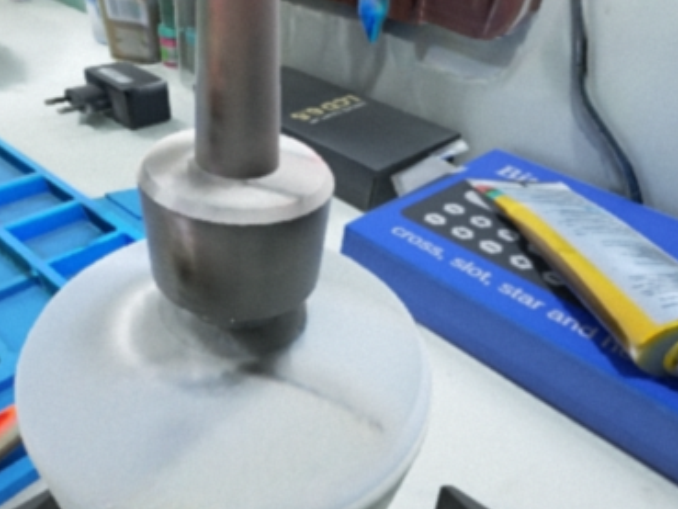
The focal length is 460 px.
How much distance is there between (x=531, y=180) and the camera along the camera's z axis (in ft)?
0.937

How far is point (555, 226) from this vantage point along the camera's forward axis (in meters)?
0.212

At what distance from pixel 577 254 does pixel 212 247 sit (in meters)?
0.181

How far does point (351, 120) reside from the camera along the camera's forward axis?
33.5 cm

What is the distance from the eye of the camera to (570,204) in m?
0.237

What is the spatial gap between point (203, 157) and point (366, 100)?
1.117 feet

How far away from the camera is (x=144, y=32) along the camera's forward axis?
0.463m

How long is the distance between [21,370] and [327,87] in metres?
0.360

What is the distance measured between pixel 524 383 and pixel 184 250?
0.578ft

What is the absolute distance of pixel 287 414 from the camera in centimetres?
4.8

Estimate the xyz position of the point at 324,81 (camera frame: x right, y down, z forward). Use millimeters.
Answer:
(-15, -121, 397)

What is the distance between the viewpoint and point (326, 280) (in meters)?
0.068

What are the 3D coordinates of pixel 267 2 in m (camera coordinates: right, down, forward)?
(-0.006, -0.018, 0.041)

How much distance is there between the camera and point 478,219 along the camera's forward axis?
244 millimetres
